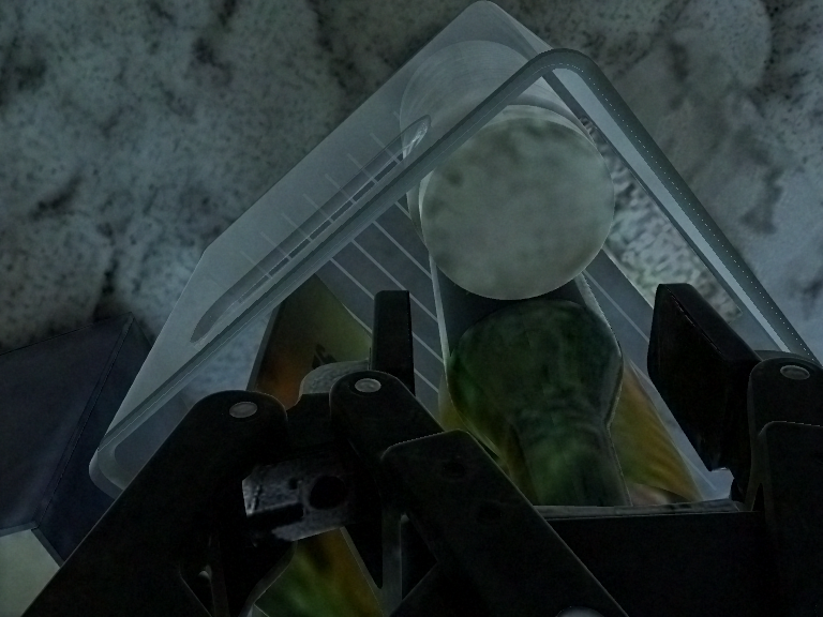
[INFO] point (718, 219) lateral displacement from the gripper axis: Right by 10 centimetres.
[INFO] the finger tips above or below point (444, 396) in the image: Above.
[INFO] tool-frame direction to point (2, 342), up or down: Down.
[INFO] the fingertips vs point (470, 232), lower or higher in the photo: Lower.
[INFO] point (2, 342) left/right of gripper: Left.
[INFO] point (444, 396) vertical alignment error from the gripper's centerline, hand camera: Down by 9 centimetres.
